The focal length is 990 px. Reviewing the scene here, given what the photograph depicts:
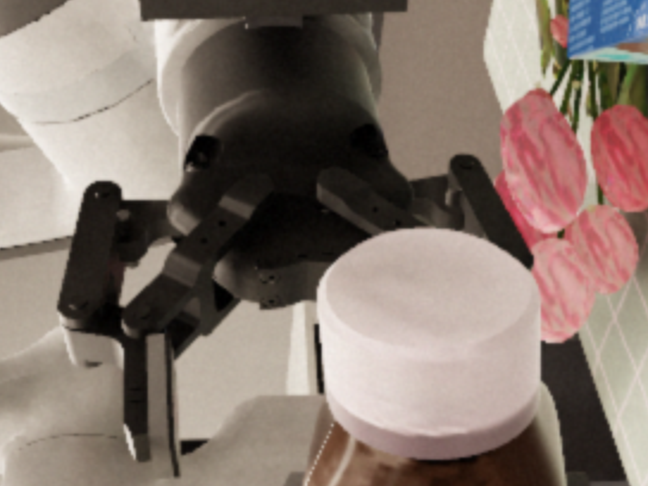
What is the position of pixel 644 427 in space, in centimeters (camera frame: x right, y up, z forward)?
(18.5, -10.8, 55.8)

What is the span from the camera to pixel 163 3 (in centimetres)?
33.6

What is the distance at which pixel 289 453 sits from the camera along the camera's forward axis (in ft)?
2.444

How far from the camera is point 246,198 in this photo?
33.0cm

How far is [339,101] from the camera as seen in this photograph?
1.140ft

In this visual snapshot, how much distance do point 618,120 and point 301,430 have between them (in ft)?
1.181

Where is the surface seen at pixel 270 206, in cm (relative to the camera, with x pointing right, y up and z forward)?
(-1.7, 1.2, 33.6)

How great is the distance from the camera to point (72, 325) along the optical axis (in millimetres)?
307

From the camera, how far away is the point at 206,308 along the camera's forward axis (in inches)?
12.88

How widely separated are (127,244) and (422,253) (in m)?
0.185

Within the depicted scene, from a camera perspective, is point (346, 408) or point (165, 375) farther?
point (165, 375)

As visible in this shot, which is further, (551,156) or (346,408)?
(551,156)

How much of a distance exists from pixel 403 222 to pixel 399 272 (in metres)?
0.162

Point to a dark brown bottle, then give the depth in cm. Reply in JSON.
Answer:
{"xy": [413, 391], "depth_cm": 15.1}

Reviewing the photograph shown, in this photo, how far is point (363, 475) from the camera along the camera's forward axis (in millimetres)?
164

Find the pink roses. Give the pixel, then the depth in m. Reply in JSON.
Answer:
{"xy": [620, 148], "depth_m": 0.505}

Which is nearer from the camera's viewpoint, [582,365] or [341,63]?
[341,63]

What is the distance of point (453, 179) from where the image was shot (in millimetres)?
352

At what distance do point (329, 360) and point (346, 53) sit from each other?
23.0 centimetres
